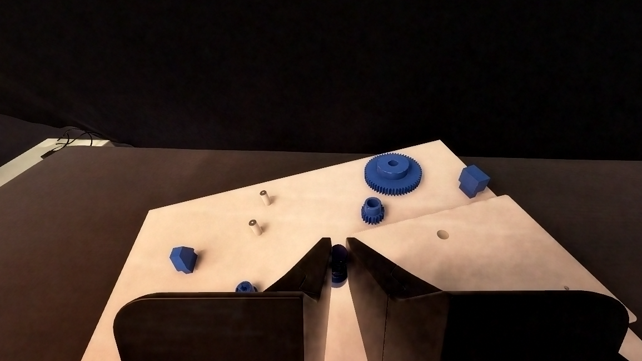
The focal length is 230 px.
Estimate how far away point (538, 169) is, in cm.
24.7
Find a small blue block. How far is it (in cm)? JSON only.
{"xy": [183, 261], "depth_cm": 20.4}
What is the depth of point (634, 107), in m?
0.567
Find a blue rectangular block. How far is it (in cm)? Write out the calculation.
Position in the image: (473, 174)
Opposite edges: (463, 192), (480, 170)
Size in pixels = sqrt((480 - 463)^2 + (192 - 170)^2) = 28 px
True size ≈ 2.8 cm
Distance = focal length * true size / size in pixels = 230 * 2.8 / 28 = 23.0 cm
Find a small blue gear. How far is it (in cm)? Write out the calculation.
Position in the image: (369, 212)
Opposite edges: (372, 197), (372, 224)
Size in pixels = 224 - 197 = 27 px
True size ≈ 2.7 cm
Distance = focal length * true size / size in pixels = 230 * 2.7 / 27 = 23.0 cm
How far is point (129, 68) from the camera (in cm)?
75.0
